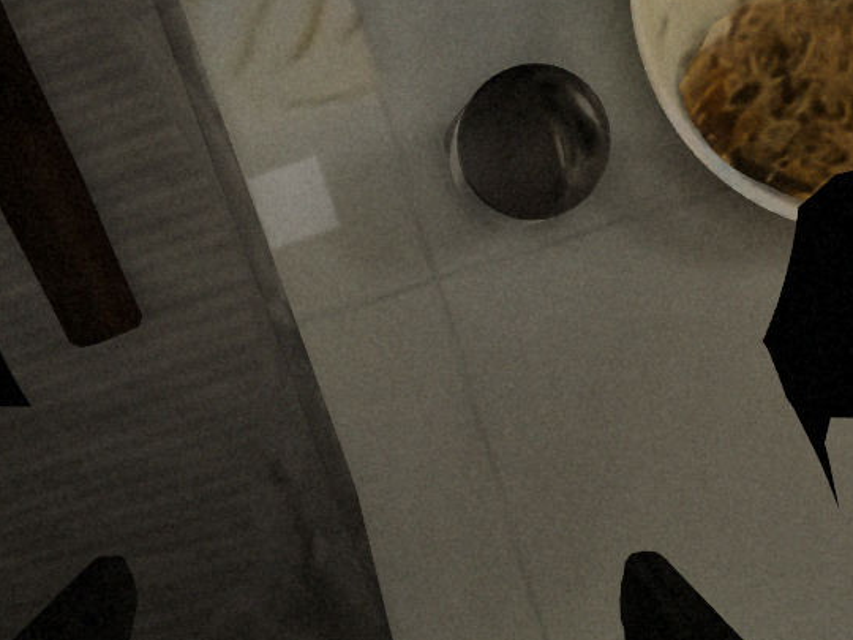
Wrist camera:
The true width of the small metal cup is 68mm.
